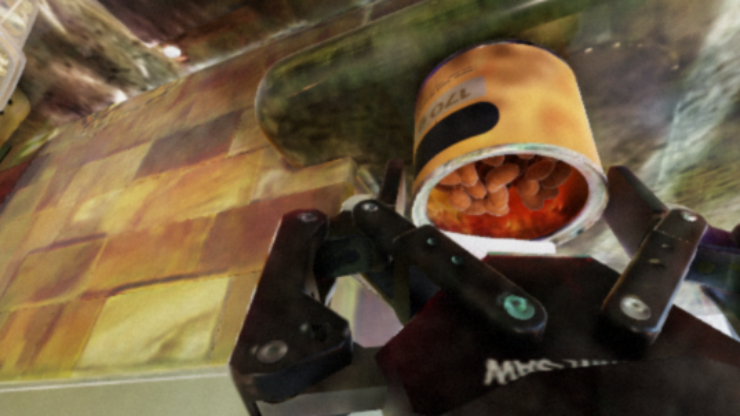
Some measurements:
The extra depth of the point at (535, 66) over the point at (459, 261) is 6 centimetres.
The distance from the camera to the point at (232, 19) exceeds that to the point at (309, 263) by 26 centimetres.
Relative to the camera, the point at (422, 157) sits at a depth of 15 centimetres.
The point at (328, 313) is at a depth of 8 centimetres.
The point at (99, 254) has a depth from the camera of 30 centimetres.
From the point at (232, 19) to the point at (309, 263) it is 33 centimetres.
